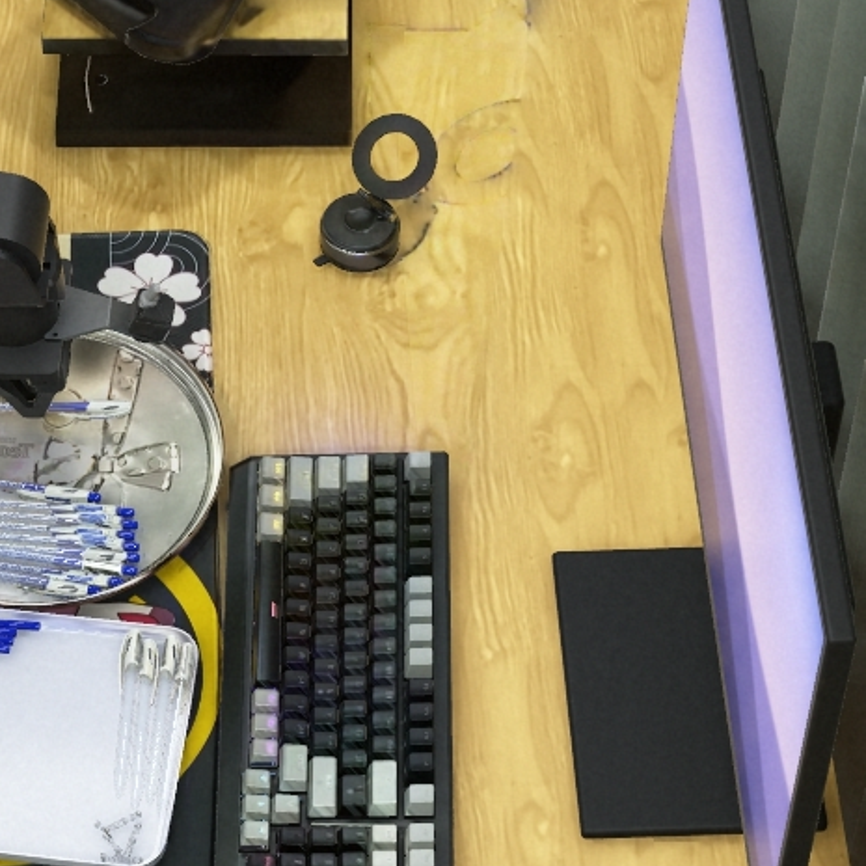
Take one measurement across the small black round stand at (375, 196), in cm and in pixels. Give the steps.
True size ≈ 12.0 cm
Edges: (343, 269), (412, 117)
Size in pixels = sqrt((412 - 343)^2 + (269 - 117)^2) = 167 px
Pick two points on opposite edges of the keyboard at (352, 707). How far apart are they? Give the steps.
True size ≈ 14.9 cm
Edges: (221, 707), (452, 707)
Size in pixels = 452 - 221 = 231 px
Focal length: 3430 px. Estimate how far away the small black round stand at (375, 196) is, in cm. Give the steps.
Distance from the camera = focal length * true size / size in pixels = 3430 * 12.0 / 167 = 246.5 cm
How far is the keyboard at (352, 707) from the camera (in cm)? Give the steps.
Distance from the camera = focal length * true size / size in pixels = 3430 * 14.9 / 231 = 221.2 cm
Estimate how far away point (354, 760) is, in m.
2.163
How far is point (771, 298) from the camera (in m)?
1.836
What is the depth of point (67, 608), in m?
2.284
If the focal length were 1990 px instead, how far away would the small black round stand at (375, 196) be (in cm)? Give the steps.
Distance from the camera = focal length * true size / size in pixels = 1990 * 12.0 / 167 = 143.0 cm
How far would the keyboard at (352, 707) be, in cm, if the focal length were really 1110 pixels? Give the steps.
Distance from the camera = focal length * true size / size in pixels = 1110 * 14.9 / 231 = 71.6 cm
